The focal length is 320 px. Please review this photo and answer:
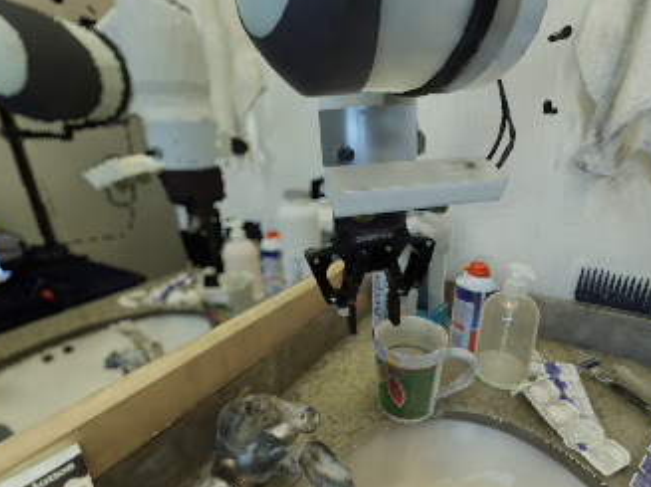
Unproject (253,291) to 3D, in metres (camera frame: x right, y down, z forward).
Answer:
(-0.081, 0.061, 0.403)

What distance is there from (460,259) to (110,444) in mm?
567

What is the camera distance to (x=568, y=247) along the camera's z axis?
1.605ft

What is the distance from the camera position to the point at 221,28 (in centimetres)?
33.3

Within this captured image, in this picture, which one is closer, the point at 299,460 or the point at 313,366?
the point at 299,460

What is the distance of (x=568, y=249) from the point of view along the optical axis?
490mm

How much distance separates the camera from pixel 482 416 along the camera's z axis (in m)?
0.384

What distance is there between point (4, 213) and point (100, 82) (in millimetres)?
110

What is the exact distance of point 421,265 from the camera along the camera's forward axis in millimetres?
341

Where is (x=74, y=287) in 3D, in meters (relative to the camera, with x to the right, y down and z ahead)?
(-0.181, 0.035, 0.259)

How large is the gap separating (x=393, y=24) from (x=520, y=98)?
45.5 cm

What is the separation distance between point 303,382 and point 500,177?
0.384 m

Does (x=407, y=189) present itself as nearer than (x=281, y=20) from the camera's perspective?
No

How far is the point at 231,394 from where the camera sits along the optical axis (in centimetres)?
37.4

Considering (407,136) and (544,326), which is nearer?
(407,136)

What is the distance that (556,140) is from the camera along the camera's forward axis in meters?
0.472

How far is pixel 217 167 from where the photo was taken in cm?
34.5
